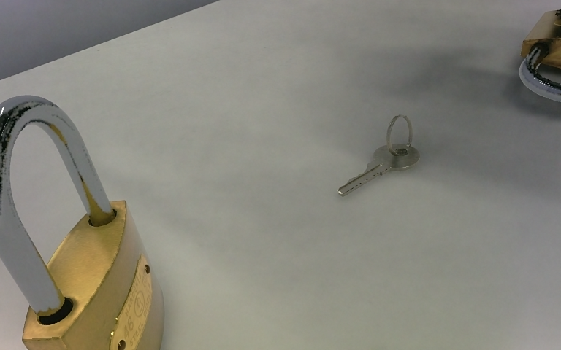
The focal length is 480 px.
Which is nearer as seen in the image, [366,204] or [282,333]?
[282,333]

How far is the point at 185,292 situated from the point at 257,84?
0.543 ft

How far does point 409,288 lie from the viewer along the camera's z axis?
0.15 meters

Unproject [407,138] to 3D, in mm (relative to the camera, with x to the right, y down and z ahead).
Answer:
(58, -17, 222)

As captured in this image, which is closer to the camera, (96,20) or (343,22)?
(343,22)

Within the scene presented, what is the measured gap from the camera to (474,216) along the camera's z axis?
173mm

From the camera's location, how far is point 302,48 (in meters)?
0.34

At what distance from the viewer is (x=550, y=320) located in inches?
5.26

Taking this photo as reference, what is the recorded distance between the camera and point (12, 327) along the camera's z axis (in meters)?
0.16

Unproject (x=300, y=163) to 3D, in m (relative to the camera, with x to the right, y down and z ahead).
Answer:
(0.009, -0.005, 0.217)

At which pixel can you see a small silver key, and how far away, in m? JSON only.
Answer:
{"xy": [380, 162], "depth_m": 0.204}

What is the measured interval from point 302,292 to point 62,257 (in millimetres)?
72

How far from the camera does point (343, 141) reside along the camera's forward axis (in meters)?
0.23

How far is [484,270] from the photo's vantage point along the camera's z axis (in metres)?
0.15

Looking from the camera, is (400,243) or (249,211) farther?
(249,211)

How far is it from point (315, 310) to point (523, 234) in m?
0.07

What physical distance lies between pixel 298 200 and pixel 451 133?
0.08 meters

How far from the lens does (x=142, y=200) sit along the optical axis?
0.21 meters
